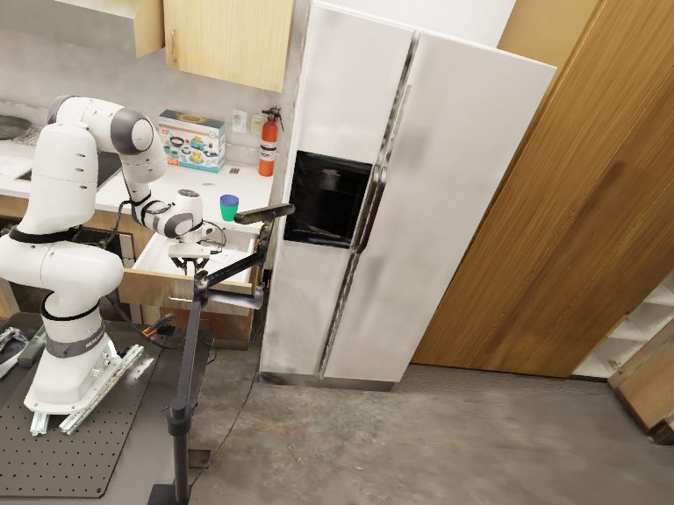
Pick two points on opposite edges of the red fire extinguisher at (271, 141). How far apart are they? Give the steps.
Real span ≈ 36.2 cm
Endpoints: (269, 176), (273, 107)
Apparent span = √((273 - 269)² + (176 - 107)²) = 69 px
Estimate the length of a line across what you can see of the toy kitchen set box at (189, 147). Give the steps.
Real span ≈ 25.9 cm
Endpoints: (186, 167), (196, 115)
Apparent span = √((196 - 186)² + (167 - 115)²) = 53 px
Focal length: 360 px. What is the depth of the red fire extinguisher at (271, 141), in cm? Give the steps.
Distance from the camera = focal length · real span / apparent span = 360 · 36.2 / 69 = 188.9 cm
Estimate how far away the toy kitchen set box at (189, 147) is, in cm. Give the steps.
Distance from the camera = focal length · real span / apparent span = 360 · 25.9 / 53 = 175.9 cm
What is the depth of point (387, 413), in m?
1.947
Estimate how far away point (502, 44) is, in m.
1.713
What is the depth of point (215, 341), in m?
2.013
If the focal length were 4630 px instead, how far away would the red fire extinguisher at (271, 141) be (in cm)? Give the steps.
Distance from the camera = focal length · real span / apparent span = 4630 · 36.2 / 69 = 2429.1 cm
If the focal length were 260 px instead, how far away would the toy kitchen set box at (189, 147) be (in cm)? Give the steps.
Distance from the camera = focal length · real span / apparent span = 260 · 25.9 / 53 = 127.1 cm
